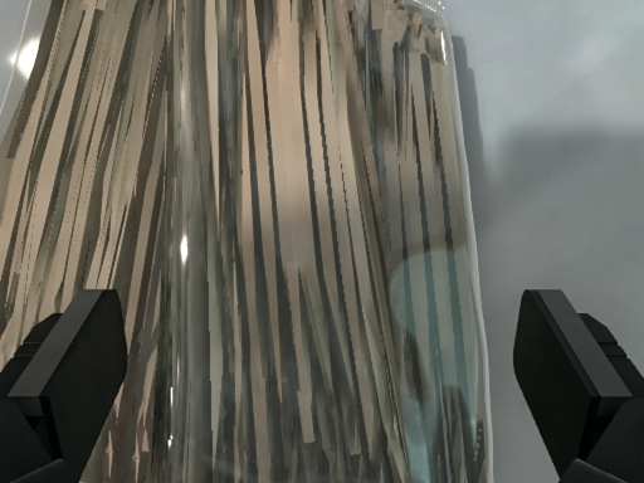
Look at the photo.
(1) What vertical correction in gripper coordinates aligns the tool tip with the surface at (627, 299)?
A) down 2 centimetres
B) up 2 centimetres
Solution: A
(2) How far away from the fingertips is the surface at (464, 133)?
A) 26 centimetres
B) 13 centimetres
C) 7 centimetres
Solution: C
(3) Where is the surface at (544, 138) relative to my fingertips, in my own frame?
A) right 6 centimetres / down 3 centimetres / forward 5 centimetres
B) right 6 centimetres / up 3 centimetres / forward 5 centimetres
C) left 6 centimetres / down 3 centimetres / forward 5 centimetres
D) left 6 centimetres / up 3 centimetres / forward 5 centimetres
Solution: B
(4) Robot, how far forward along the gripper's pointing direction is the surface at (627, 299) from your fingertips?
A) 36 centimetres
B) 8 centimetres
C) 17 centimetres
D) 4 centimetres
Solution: D
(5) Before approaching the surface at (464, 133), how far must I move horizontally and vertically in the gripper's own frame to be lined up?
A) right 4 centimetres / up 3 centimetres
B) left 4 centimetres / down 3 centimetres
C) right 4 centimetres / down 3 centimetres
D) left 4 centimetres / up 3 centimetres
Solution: A
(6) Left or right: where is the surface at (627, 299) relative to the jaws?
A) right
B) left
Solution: A
